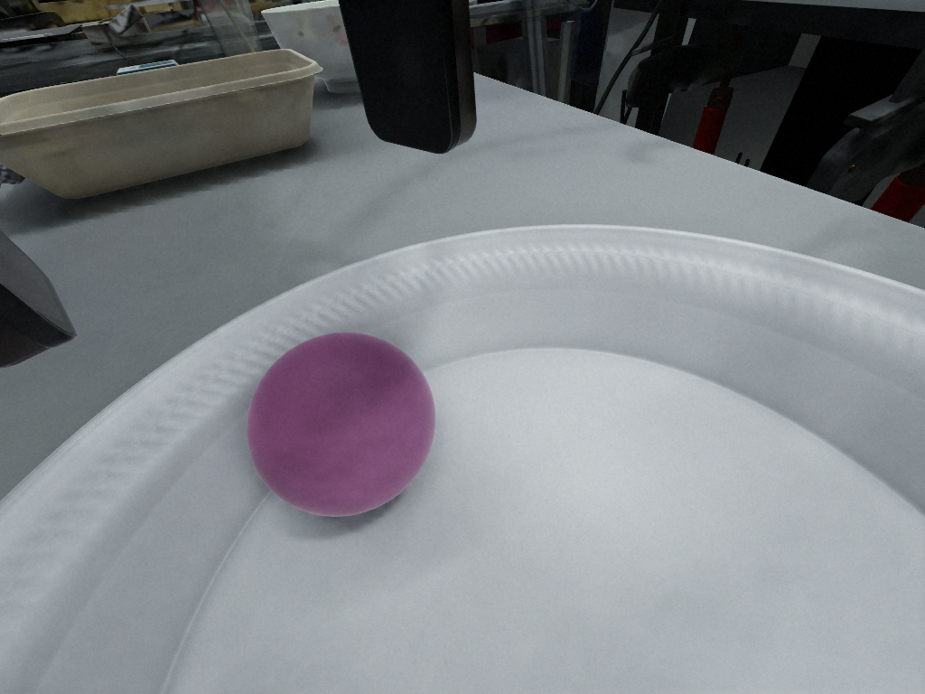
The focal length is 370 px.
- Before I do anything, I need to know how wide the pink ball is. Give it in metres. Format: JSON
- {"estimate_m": 0.036}
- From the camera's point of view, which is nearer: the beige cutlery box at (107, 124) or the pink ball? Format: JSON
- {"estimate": "pink ball"}
